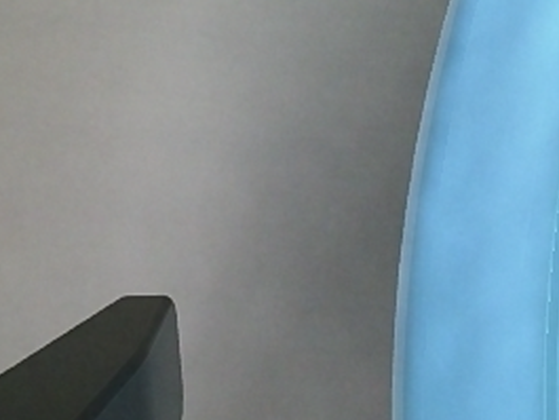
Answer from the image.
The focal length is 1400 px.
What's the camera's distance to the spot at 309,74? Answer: 20.7cm or so.
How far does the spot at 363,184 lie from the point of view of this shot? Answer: Around 20.6cm.
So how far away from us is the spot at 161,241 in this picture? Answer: The spot at 161,241 sits about 20.3cm away.
